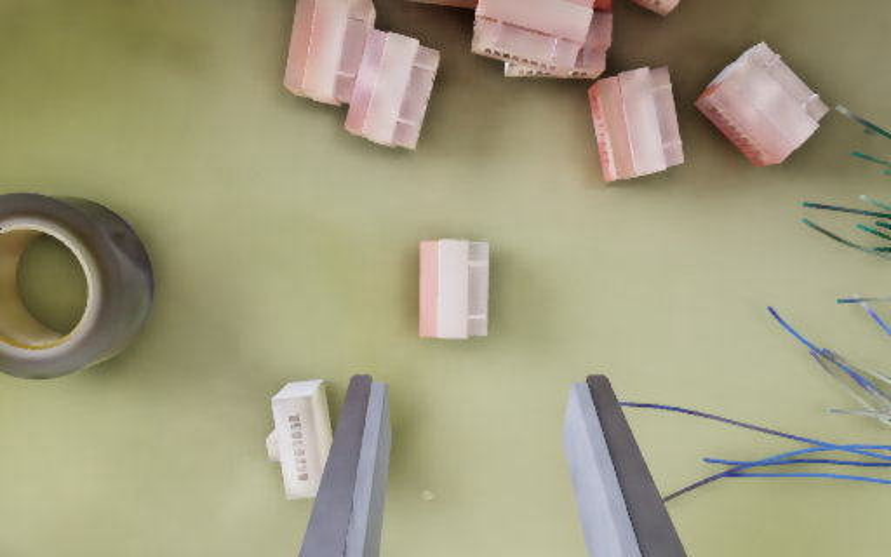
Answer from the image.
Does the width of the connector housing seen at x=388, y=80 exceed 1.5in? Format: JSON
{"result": false}
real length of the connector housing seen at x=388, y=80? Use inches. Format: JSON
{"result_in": 1.3}
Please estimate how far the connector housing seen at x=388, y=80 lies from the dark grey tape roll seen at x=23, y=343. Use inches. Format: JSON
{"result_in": 5.6}
